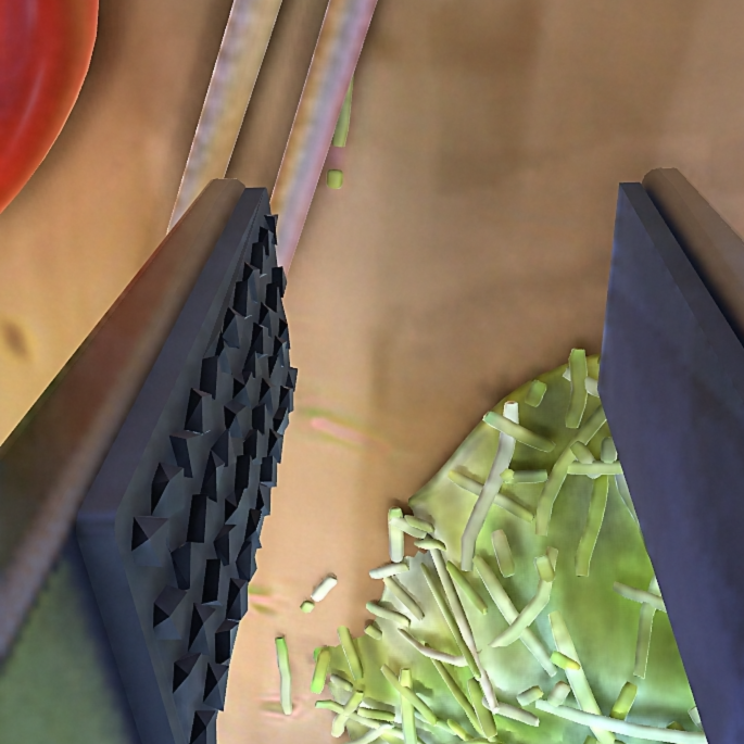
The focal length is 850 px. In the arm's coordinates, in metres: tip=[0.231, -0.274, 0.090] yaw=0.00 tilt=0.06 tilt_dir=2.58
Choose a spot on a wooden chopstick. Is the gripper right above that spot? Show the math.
Wooden chopstick: at (257, 24)
Where the gripper would land: (453, 171)
Gap right in the image ≈ -0.026 m
Gap up in the image ≈ 0.021 m
Image right, in the arm's axes = (cos(yaw), sin(yaw)) = (cos(0.00), sin(0.00)) = (1.000, 0.000)
Image up, in the arm's axes = (-sin(yaw), cos(yaw)) = (0.000, 1.000)
Move = gap right × image right + gap up × image up = -0.026 × (1.000, 0.000) + 0.021 × (0.000, 1.000) = (-0.026, 0.021) m
New position = tip + move = (0.231, -0.274) + (-0.026, 0.021) = (0.205, -0.253) m
Distance to move = √((-0.026)² + 0.021²) = 0.033 m
Lined up (within 0.02 m)? 0.033 ≥ 0.02, so no
